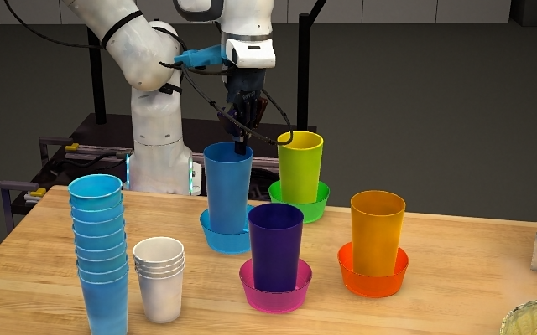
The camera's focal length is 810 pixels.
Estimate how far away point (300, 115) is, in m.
2.194
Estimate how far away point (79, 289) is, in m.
1.368
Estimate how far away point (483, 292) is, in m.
1.363
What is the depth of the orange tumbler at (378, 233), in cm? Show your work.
True size ≈ 7.9 cm
Opposite edges: (351, 233), (400, 233)
Size in the image = 400 - 351 = 49 px
Distance from the camera = focal length * true size / size in the image = 810 * 7.9 / 49 = 130.6 cm
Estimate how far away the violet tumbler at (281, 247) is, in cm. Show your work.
True size ≈ 7.7 cm
Opposite edges: (251, 247), (300, 247)
Size in the image = 300 - 251 = 49 px
Distance from the camera = focal length * true size / size in the image = 810 * 7.7 / 49 = 127.3 cm
